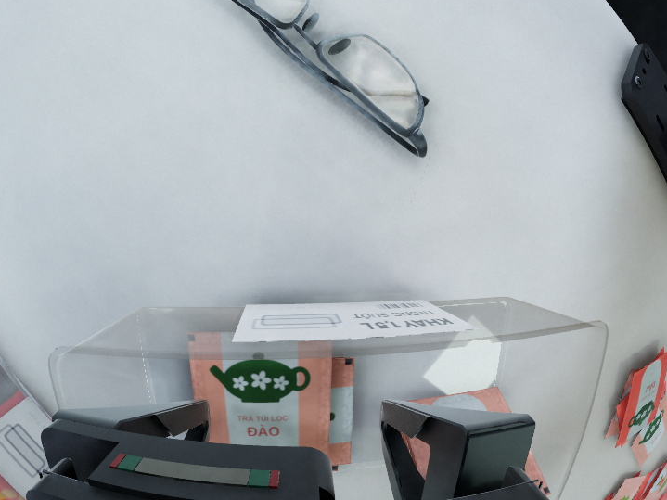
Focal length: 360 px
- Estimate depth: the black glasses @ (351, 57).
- Depth: 14.5 cm.
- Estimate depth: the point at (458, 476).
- Depth: 7.2 cm.
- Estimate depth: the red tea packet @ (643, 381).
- Depth: 20.5 cm.
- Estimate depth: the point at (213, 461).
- Depth: 5.9 cm.
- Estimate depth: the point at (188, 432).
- Depth: 12.5 cm.
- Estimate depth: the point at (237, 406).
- Depth: 15.0 cm.
